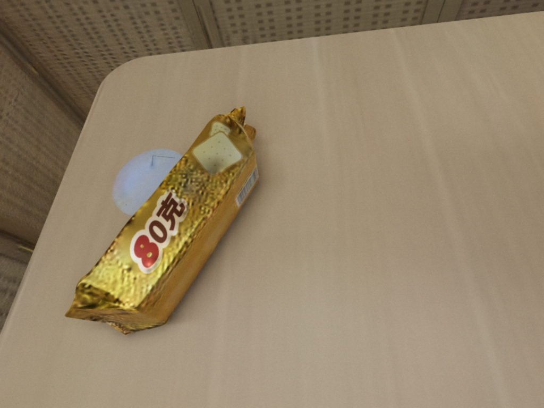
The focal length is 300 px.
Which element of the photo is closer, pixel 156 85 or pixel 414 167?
pixel 414 167

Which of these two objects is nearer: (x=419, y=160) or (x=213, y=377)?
(x=213, y=377)

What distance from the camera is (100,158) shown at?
320 millimetres

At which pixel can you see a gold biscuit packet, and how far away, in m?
(117, 294), 0.188 m

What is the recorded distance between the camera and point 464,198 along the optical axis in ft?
0.814

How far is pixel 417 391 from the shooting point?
19.1 cm

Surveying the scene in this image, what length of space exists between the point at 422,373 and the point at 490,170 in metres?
0.174

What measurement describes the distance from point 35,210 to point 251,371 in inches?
27.00

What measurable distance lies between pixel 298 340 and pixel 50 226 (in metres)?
0.251

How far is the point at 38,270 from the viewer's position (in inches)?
10.44

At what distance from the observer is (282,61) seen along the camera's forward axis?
359 millimetres

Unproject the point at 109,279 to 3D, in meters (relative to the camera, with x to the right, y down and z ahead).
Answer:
(-0.103, 0.048, 0.192)

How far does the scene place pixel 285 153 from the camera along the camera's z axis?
0.293m

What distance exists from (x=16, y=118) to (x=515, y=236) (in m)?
0.933

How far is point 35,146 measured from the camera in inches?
28.91

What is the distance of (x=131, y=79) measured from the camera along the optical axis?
1.238ft

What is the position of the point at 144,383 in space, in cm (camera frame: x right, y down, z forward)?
(-8.9, 12.6, 21.2)

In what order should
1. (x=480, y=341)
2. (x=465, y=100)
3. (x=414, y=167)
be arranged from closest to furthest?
1. (x=480, y=341)
2. (x=414, y=167)
3. (x=465, y=100)
